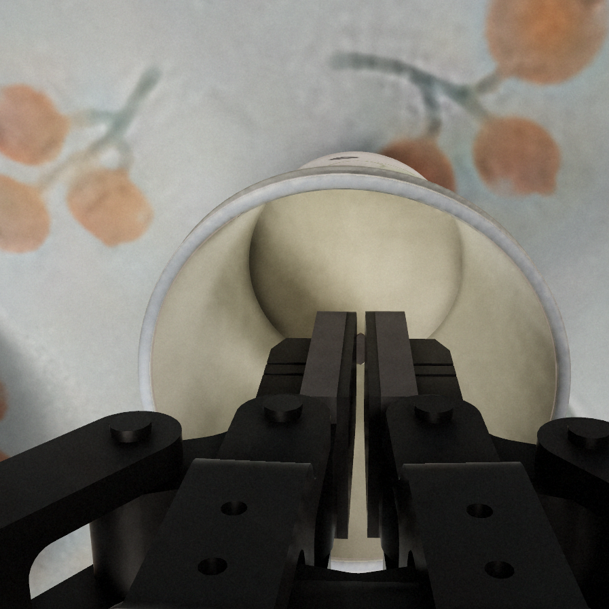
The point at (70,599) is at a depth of 11.3 centimetres.
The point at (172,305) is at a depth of 15.8 centimetres.
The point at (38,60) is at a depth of 22.4 centimetres.
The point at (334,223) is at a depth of 22.1 centimetres.
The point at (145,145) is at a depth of 22.9 centimetres.
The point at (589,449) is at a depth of 10.6 centimetres.
